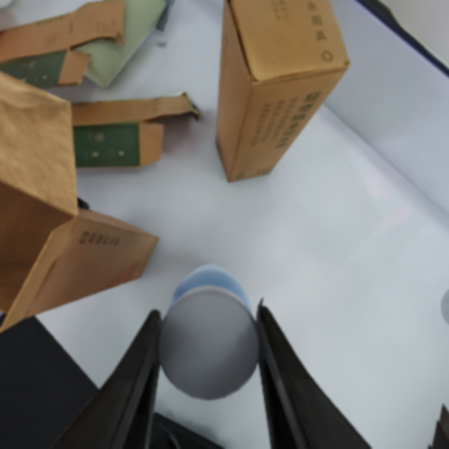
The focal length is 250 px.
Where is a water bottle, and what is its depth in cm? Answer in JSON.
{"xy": [220, 314], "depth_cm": 10.4}
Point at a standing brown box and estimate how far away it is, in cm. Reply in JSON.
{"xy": [265, 38], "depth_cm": 14.7}
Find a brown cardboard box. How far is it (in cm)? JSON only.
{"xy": [38, 225], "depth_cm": 19.2}
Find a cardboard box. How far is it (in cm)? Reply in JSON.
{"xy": [38, 63], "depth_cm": 30.8}
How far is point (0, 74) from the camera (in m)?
0.095
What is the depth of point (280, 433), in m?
0.088
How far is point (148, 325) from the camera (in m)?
0.097
